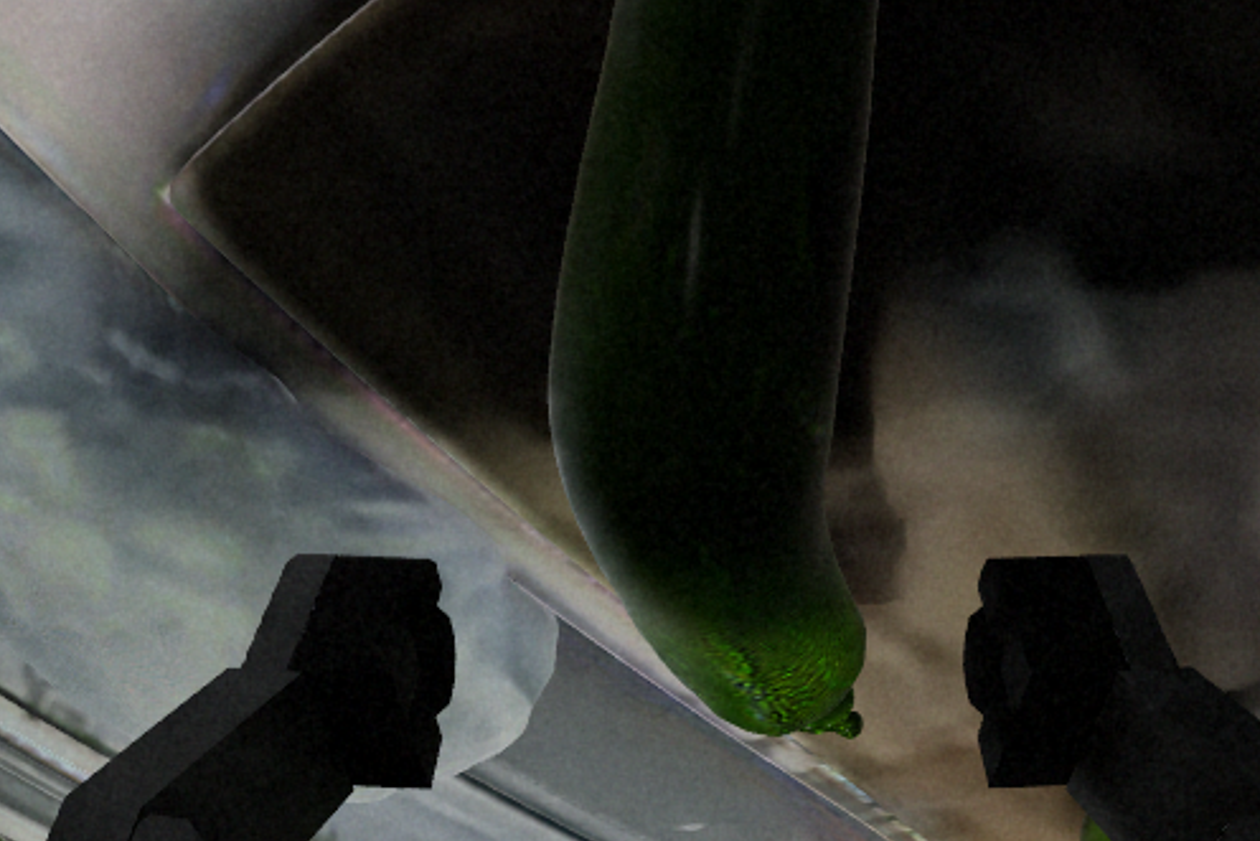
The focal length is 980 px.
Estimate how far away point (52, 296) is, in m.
0.145
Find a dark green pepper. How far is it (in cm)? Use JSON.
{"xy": [704, 519], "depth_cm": 11.4}
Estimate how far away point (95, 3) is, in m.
0.115
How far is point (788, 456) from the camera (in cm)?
11.2
